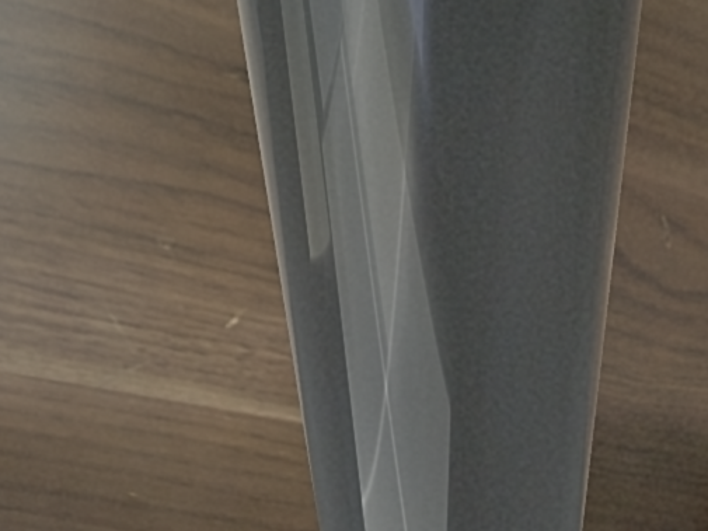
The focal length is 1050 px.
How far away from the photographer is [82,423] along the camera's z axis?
12.12 inches

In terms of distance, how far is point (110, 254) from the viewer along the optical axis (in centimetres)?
29.4

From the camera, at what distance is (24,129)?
278mm

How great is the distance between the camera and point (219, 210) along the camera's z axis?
299 millimetres

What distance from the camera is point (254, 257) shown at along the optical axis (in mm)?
306

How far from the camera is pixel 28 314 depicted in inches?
11.56

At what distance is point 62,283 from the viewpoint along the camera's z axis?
0.29 m

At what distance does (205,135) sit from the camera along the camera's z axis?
291 mm
